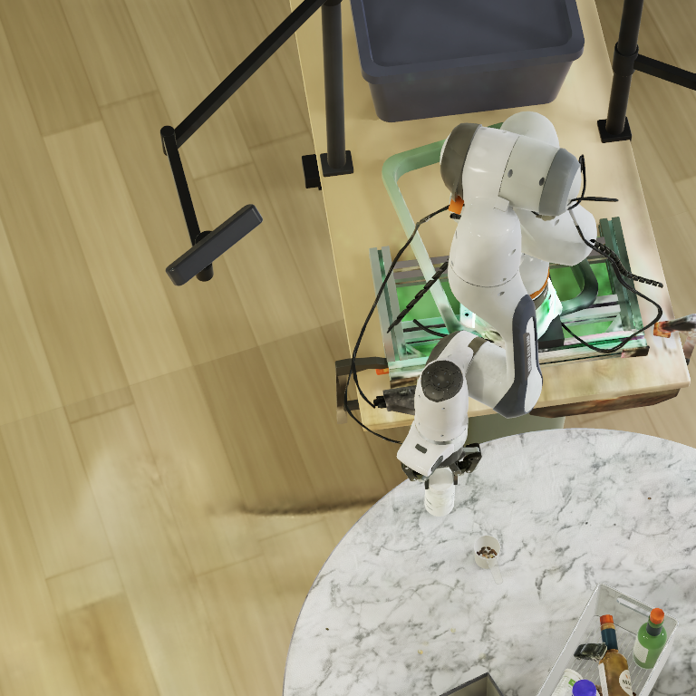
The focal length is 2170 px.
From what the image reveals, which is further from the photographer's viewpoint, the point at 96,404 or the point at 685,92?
the point at 685,92

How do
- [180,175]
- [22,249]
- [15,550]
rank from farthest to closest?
[22,249] → [15,550] → [180,175]

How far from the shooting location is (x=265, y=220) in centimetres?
507.0

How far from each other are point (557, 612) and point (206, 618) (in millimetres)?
1035

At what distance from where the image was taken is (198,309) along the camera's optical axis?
16.245 ft

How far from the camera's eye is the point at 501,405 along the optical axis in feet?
11.59

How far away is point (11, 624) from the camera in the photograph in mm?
4570

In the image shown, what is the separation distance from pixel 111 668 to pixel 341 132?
1257 millimetres

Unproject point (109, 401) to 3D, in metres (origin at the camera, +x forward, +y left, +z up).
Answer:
(4.835, 0.531, -0.120)

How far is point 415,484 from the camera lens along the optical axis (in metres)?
3.92

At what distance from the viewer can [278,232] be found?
5.05m

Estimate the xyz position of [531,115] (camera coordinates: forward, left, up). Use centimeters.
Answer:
(339.9, -28.7, 36.3)

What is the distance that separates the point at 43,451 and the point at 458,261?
1.70 metres

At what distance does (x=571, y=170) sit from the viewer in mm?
3284

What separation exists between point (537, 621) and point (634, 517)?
0.27m

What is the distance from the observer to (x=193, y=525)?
15.352ft

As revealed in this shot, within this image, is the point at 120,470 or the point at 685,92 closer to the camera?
the point at 120,470
